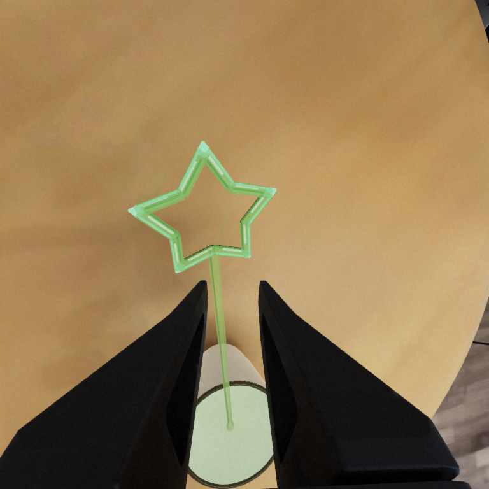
[request] hey which is nearer the gripper tips, pixel column 259, row 403 or pixel column 211, row 384? Answer in a sentence.
[reply] Between pixel column 259, row 403 and pixel column 211, row 384, the end effector is closest to pixel column 211, row 384.
[request] Where does pixel column 267, row 412 sit, left or right, with respect to the gripper? Answer in a sentence.
[reply] The lateral correction needed for pixel column 267, row 412 is to the right.
[request] What's the approach-axis offset to pixel column 267, row 412 from the fingertips? Answer in a sentence.
[reply] To be level with pixel column 267, row 412, the gripper must still advance 0.6 cm.
